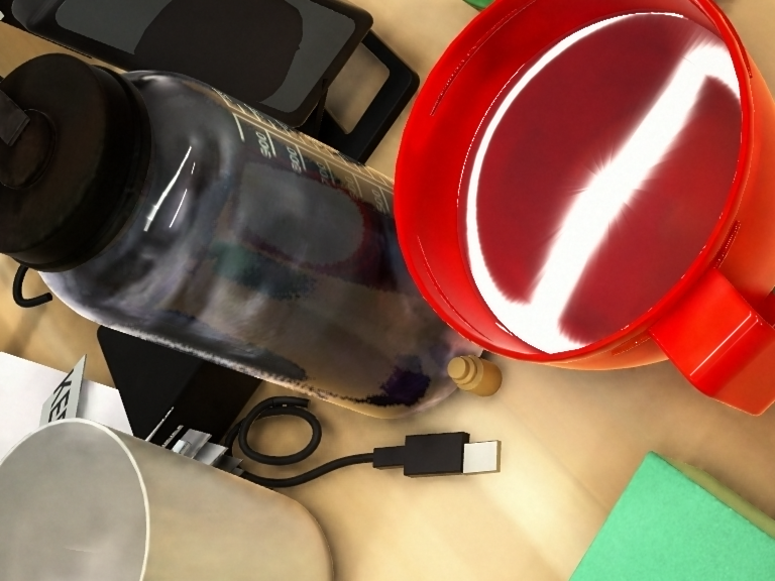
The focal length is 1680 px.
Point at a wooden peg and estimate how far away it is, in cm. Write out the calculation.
Location: (481, 384)
Endpoints: (468, 391), (481, 358)
Size in pixels = sqrt((481 - 468)**2 + (391 - 358)**2) = 35 px
Physical size ~ 1.4 cm
Depth = focal length * physical size / size in pixels = 1680 * 1.4 / 35 = 67.2 cm
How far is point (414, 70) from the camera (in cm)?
72.0
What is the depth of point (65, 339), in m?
0.81
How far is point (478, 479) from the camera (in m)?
0.65
